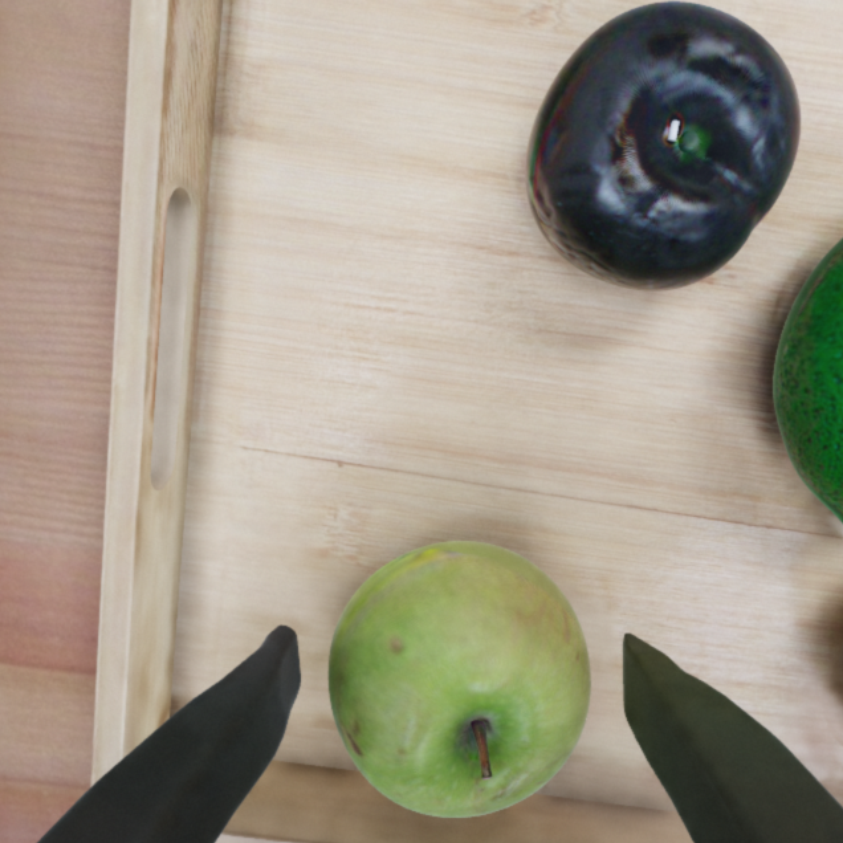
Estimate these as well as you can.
**Question:** What horizontal-and-vertical displacement aligns the gripper with the point at (626, 488)? No need to be exact. Tell me briefly.
**Answer:** About 2 inches to the right and 1 inch up.

**Question:** how much sideways and how much vertical for the gripper to target the point at (88, 516)
No need to be exact. Tell me briefly.
**Answer:** I'd say 5 inches to the left and 1 inch up.

